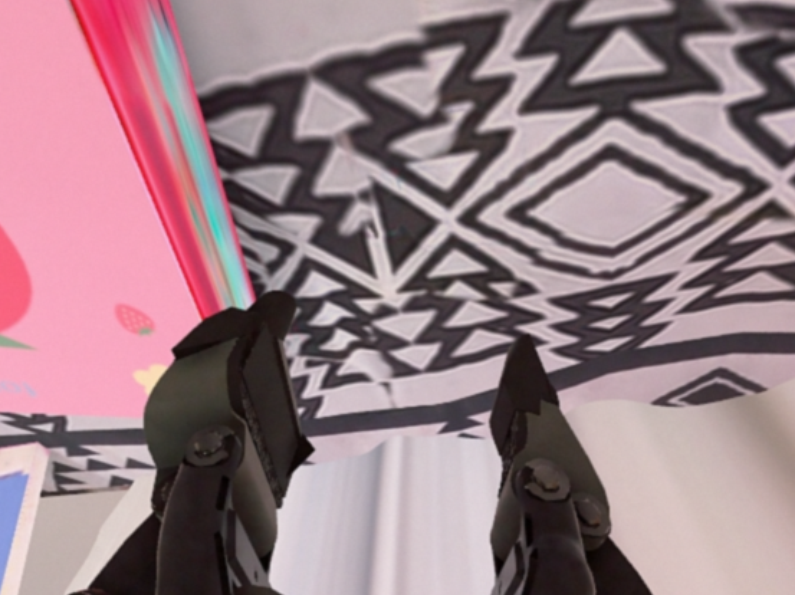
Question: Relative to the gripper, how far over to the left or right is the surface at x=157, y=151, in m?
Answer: The lateral shift required before the jaws line up with the surface at x=157, y=151 is 0.103 m to the left.

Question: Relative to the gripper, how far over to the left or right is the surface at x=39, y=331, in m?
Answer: The lateral shift required before the jaws line up with the surface at x=39, y=331 is 0.190 m to the left.

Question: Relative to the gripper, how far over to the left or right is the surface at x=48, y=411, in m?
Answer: The lateral shift required before the jaws line up with the surface at x=48, y=411 is 0.225 m to the left.

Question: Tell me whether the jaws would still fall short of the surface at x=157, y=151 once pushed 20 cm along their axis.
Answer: no

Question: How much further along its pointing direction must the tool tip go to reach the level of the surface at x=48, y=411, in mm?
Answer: Projected onto the approach axis, the distance from the fingertips to the surface at x=48, y=411 comes to 49 mm.

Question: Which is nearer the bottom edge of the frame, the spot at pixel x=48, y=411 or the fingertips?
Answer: The spot at pixel x=48, y=411 is closer to the bottom edge than the fingertips.

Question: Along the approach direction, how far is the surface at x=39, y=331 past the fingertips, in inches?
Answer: The gripper's remaining advance to be level with the surface at x=39, y=331 is 2.0 in.

